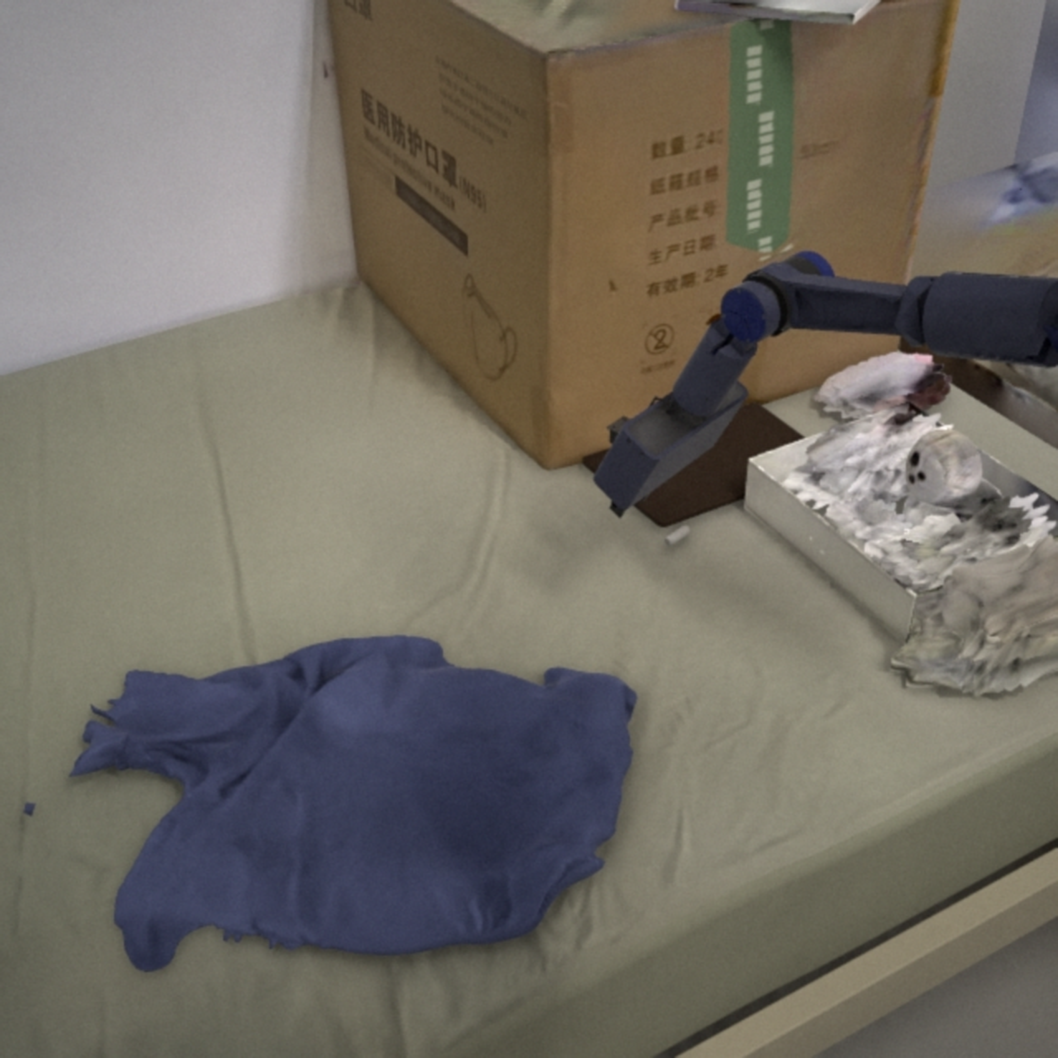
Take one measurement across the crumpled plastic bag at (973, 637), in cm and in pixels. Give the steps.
Physical size: about 12.3 cm
Endpoints: (973, 565), (973, 693)
Apparent size = 693 - 565 = 128 px
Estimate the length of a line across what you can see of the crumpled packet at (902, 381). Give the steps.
Physical size: about 17.6 cm
Endpoints: (818, 392), (950, 376)
Apparent size = sqrt((950 - 818)^2 + (392 - 376)^2) = 133 px
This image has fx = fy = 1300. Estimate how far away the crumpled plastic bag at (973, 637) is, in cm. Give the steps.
Depth = focal length * physical size / apparent size = 1300 * 12.3 / 128 = 124.9 cm
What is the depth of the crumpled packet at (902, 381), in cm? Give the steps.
Depth = focal length * physical size / apparent size = 1300 * 17.6 / 133 = 172.0 cm
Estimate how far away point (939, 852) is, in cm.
120.8
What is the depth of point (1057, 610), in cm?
120.6
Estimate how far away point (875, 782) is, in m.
1.166
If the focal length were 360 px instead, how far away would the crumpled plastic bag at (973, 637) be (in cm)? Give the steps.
Depth = focal length * physical size / apparent size = 360 * 12.3 / 128 = 34.6 cm
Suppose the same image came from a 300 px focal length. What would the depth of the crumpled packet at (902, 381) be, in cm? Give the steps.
Depth = focal length * physical size / apparent size = 300 * 17.6 / 133 = 39.7 cm
